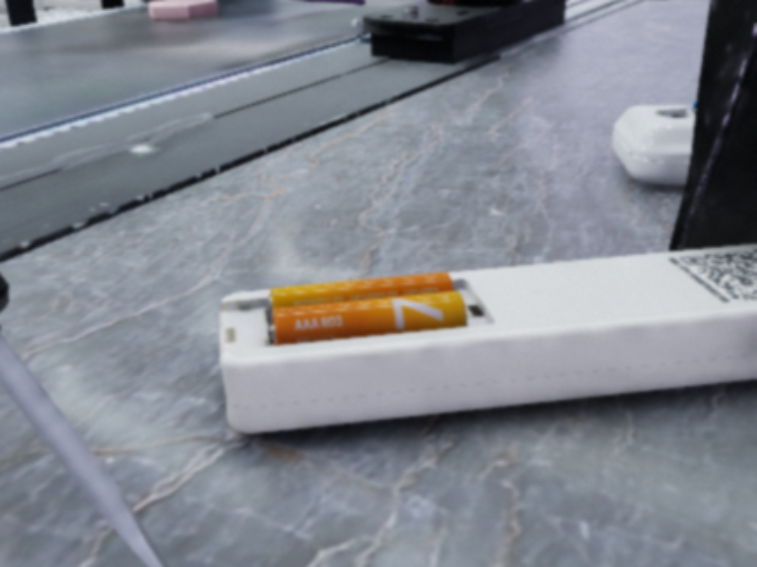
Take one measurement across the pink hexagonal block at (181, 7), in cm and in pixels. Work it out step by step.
Actual size ≈ 6.5 cm
Edges: (149, 10), (217, 5)
Apparent size = sqrt((217 - 149)^2 + (10 - 5)^2) = 68 px
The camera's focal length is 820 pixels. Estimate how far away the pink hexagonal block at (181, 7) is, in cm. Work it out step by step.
Depth = focal length * actual size / apparent size = 820 * 6.5 / 68 = 78.4 cm
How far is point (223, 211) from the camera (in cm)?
31.5
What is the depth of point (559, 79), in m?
0.478
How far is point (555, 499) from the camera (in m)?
0.159
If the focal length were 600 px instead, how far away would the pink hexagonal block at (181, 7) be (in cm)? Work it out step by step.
Depth = focal length * actual size / apparent size = 600 * 6.5 / 68 = 57.4 cm
